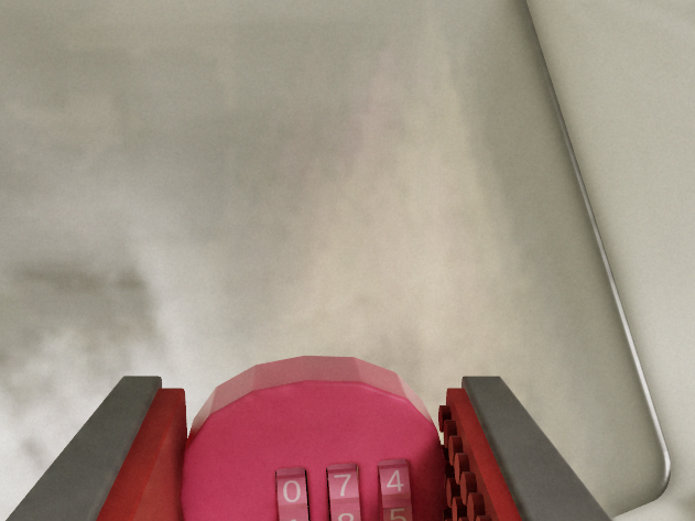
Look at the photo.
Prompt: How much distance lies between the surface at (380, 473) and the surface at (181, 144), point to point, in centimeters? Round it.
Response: 12 cm

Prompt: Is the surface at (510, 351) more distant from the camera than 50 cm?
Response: Nope

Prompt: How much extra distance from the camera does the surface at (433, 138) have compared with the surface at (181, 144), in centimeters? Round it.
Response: 4 cm

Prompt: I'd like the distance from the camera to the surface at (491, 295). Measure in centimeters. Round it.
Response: 22 cm

